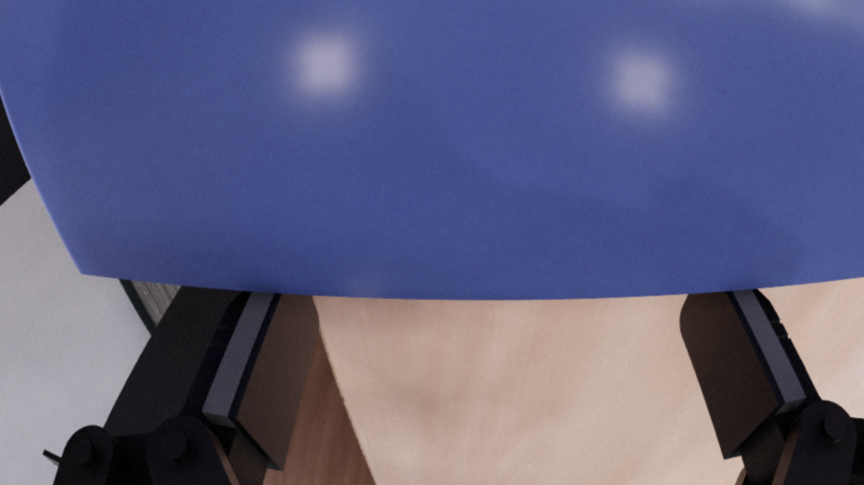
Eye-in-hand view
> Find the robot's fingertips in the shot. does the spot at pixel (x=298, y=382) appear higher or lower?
lower
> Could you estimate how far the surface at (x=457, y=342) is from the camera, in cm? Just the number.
14.1
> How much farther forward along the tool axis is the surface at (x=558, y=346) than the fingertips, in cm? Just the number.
1.9
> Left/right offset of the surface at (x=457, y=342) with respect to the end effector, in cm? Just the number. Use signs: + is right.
-1.2
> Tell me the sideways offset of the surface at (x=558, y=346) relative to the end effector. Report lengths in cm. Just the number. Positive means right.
+2.2
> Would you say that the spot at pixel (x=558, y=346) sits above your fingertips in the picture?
no
